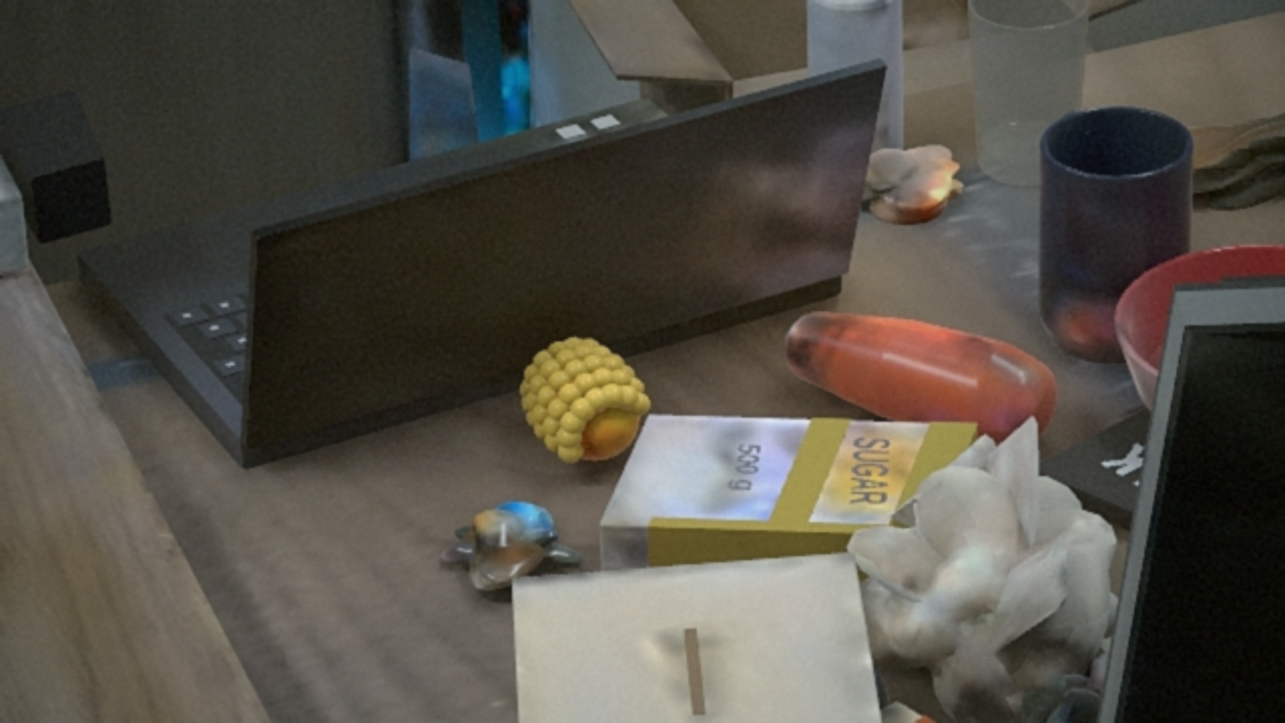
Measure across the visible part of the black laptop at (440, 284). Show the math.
True span ~ 38.3 cm
Edge pixels: (151, 363), (867, 169)
Apparent span = sqrt((867 - 151)**2 + (363 - 169)**2) = 742 px
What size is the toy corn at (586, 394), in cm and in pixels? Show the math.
True span ~ 5.7 cm
Edge pixels: (542, 439), (622, 359)
Apparent span = sqrt((622 - 542)**2 + (439 - 359)**2) = 113 px
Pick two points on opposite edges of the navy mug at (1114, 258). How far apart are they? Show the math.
True span ~ 13.3 cm
Edge pixels: (1112, 363), (1118, 106)
Apparent span = sqrt((1118 - 1112)**2 + (363 - 106)**2) = 257 px
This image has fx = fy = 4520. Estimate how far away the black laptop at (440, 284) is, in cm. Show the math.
Distance from the camera = focal length * true span / apparent span = 4520 * 38.3 / 742 = 233.3 cm
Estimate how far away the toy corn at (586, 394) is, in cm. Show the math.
Distance from the camera = focal length * true span / apparent span = 4520 * 5.7 / 113 = 228.0 cm
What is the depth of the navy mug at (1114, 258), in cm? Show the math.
Distance from the camera = focal length * true span / apparent span = 4520 * 13.3 / 257 = 233.9 cm
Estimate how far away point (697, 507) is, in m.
2.16
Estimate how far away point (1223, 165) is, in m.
2.46
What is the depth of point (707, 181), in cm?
228.5
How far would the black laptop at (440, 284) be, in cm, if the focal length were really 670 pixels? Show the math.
Distance from the camera = focal length * true span / apparent span = 670 * 38.3 / 742 = 34.6 cm
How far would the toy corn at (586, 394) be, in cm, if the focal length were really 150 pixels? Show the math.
Distance from the camera = focal length * true span / apparent span = 150 * 5.7 / 113 = 7.6 cm
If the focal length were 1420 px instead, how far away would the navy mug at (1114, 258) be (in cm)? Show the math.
Distance from the camera = focal length * true span / apparent span = 1420 * 13.3 / 257 = 73.5 cm
